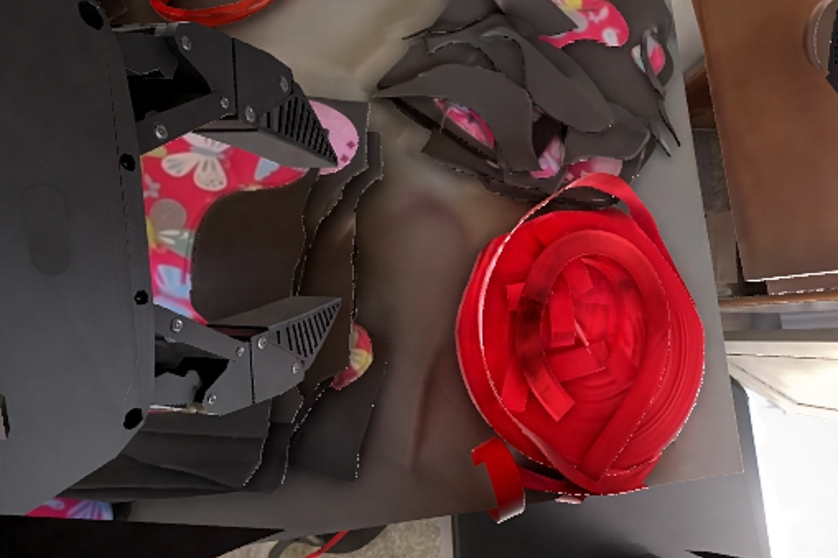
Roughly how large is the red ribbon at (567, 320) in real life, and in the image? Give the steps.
Physical span: about 21.4 cm
Edge pixels: (518, 220), (646, 477)
Span in pixels = sqrt((646 - 518)^2 + (477 - 220)^2) = 287 px
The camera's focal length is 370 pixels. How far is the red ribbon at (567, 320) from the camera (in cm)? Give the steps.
Depth = focal length * physical span / span in pixels = 370 * 21.4 / 287 = 27.6 cm
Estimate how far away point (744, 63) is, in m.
0.507
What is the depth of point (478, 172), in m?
0.299
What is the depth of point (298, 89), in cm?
15.0
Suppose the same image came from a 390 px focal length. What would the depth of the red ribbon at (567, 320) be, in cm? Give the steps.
Depth = focal length * physical span / span in pixels = 390 * 21.4 / 287 = 29.1 cm
